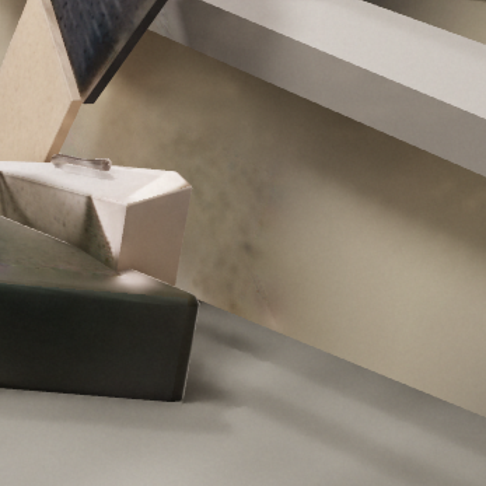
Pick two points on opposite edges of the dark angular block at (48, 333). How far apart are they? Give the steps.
Actual span ≈ 15.6 cm
Endpoints: (42, 392), (59, 239)
Span in pixels = √((59 - 42)² + (392 - 239)²) = 154 px
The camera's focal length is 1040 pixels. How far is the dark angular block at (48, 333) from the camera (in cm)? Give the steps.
Distance from the camera = focal length × actual span / span in pixels = 1040 × 15.6 / 154 = 105.4 cm
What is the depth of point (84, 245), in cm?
104.3
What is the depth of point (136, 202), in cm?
100.8
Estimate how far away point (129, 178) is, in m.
1.074
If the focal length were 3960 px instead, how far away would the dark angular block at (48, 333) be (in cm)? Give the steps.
Distance from the camera = focal length × actual span / span in pixels = 3960 × 15.6 / 154 = 401.1 cm
